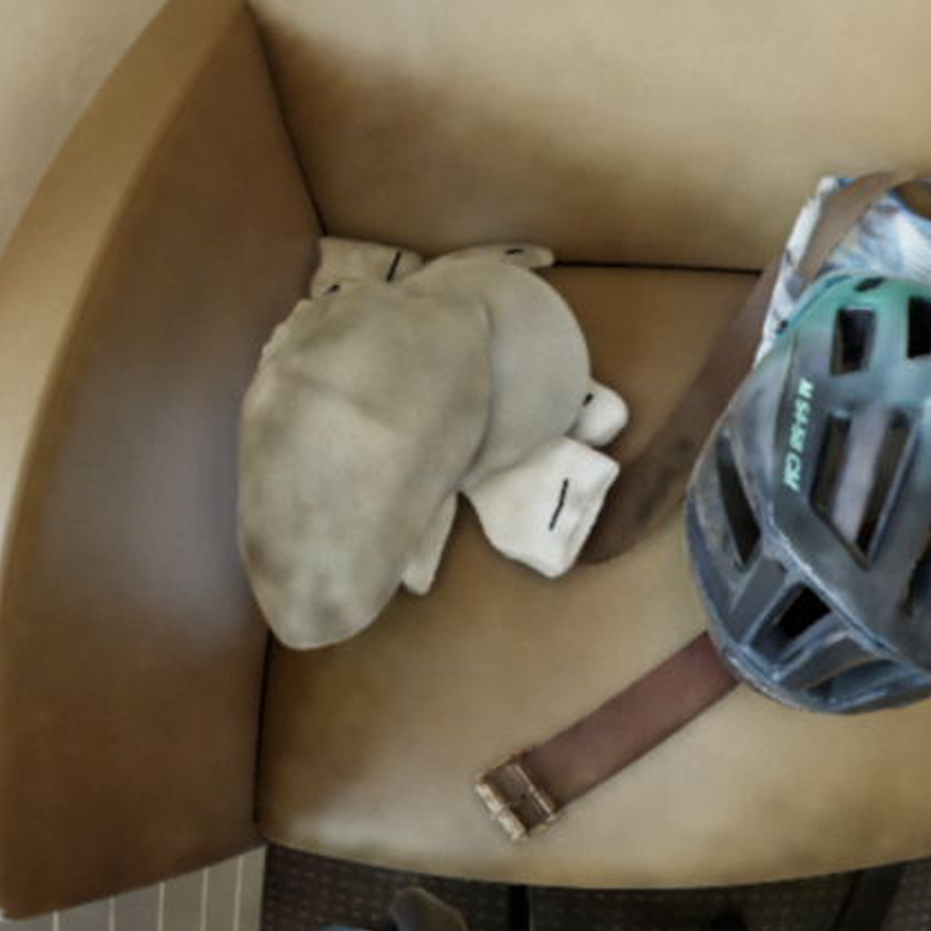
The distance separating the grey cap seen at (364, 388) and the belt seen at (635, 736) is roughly 0.26 m.
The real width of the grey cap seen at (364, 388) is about 0.13 m.
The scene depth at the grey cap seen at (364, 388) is 0.34 m.
